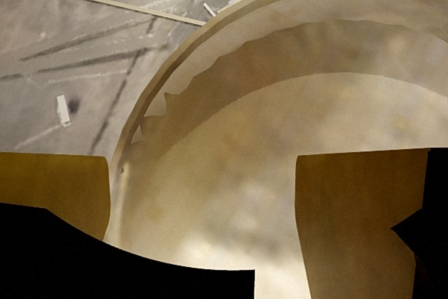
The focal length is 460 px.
Which way is the surface at (408, 68) from the fingertips, left or right, and how far?
(A) right: 7.2 cm (B) left: 7.2 cm
-> A
Is the surface at (395, 80) leftwards compared to the claw?
(A) No (B) Yes
-> A
What side-to-side motion aligns the claw with the surface at (188, 71)?
-> Left: 0.8 cm.
From the gripper's perspective, how far above or below its aim is the surface at (395, 80)?
-> Up: 0.7 cm.
What vertical jog, in the end effector's frame, puts the fingertips in line with the surface at (408, 68)?
-> Up: 1.1 cm.
Robot, how far forward along the approach axis is the surface at (395, 80) from your fingertips?
(A) 1.1 cm (B) 4.0 cm (C) 2.2 cm (D) 7.6 cm
-> D
